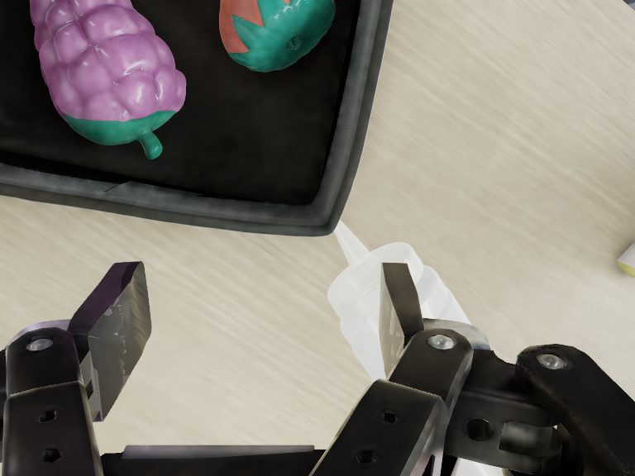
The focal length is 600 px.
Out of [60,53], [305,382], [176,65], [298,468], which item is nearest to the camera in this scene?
[298,468]

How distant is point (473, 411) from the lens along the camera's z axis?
109mm

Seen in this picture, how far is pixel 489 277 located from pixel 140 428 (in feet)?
0.608

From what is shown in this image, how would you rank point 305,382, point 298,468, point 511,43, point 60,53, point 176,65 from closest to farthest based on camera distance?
point 298,468, point 60,53, point 176,65, point 511,43, point 305,382

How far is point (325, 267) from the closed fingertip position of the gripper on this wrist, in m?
0.124

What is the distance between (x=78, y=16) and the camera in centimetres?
21.1

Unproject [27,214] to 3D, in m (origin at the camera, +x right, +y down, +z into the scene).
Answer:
(-0.127, -0.010, 0.265)

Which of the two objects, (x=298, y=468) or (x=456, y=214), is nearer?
(x=298, y=468)

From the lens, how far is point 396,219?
286 mm

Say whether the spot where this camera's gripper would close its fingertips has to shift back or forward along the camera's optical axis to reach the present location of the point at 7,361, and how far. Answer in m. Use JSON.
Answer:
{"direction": "back", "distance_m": 0.056}

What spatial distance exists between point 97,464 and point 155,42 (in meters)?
0.178

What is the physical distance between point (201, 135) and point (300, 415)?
145 millimetres

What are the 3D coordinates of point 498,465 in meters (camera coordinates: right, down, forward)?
(0.033, 0.042, 0.111)

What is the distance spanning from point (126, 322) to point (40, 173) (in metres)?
0.130

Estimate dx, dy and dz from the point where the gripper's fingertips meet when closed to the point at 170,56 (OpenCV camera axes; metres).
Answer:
(-0.041, -0.081, 0.063)

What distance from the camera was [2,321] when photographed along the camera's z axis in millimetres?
273

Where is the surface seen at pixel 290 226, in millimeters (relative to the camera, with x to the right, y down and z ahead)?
(-9, -4, 213)

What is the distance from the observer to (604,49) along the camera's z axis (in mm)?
282

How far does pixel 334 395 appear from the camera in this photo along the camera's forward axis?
30.1cm

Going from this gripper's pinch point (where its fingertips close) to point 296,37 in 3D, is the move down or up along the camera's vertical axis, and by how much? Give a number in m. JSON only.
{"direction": "up", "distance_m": 0.088}

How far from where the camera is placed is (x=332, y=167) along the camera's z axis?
24.3cm

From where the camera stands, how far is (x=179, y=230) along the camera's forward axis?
0.901 feet

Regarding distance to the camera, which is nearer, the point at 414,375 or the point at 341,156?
the point at 414,375

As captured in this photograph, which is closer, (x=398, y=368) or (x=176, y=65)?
(x=398, y=368)

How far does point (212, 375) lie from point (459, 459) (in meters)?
0.191

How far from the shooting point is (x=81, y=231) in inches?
10.61

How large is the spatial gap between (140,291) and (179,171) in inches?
4.48
